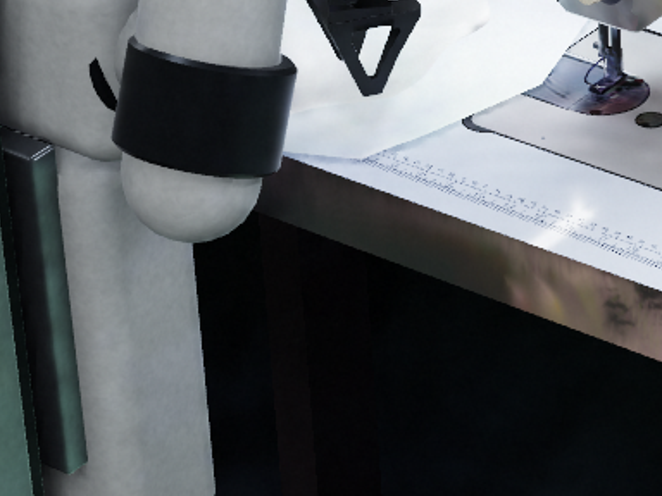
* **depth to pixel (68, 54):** 2.26 metres
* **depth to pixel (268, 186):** 2.81 metres
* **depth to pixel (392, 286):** 4.06 metres
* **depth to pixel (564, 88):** 2.84 metres
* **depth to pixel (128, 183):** 2.23 metres
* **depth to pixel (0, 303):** 2.31 metres
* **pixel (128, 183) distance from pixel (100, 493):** 0.26 metres
